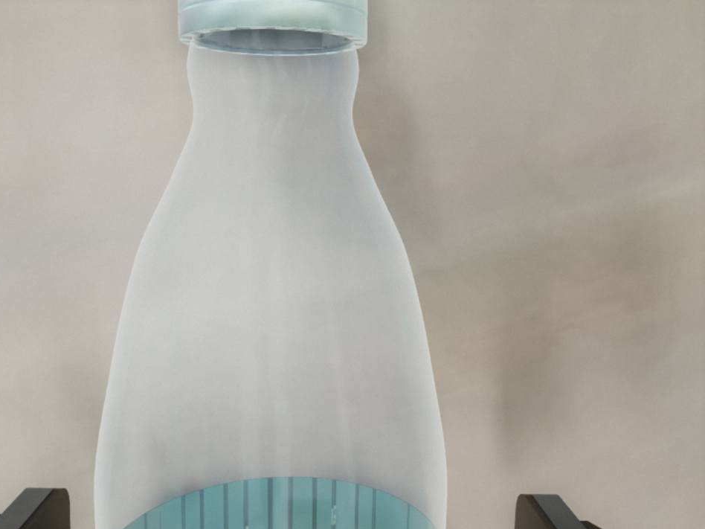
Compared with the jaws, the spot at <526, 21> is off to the right.
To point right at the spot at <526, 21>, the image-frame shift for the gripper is up.
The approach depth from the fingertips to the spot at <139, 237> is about 22mm.
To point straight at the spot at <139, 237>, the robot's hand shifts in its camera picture up.
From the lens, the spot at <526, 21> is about 158mm away.
